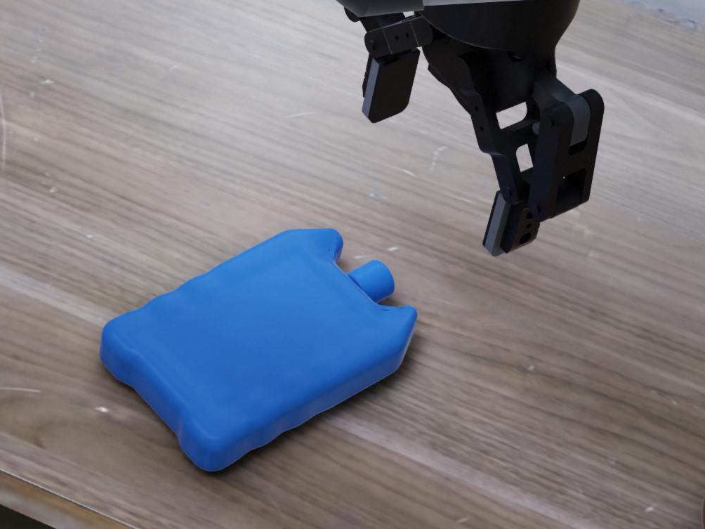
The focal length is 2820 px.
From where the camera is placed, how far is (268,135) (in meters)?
1.416

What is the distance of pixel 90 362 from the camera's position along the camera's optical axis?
130.2 cm

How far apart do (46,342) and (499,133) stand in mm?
250

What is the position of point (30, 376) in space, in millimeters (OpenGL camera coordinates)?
(-147, -51, -1291)

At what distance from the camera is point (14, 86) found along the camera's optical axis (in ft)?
4.632

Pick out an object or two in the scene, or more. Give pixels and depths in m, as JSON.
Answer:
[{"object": "blue ice pack", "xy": [294, 350], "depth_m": 1.294}]

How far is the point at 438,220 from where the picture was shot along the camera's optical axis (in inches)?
54.93

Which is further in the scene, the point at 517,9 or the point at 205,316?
the point at 205,316

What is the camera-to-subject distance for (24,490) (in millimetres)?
1255

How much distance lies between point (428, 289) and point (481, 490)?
121mm

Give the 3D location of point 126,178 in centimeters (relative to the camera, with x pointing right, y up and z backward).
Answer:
(-11.1, 4.2, -138.2)

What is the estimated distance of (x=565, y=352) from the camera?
4.431 feet

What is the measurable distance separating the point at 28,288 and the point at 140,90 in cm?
14.6

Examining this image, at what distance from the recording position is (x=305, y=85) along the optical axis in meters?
1.444

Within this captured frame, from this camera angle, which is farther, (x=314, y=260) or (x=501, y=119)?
(x=501, y=119)

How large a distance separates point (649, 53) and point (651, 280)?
6.42 inches

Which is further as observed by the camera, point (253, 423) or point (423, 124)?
point (423, 124)

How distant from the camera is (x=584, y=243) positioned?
4.594 ft
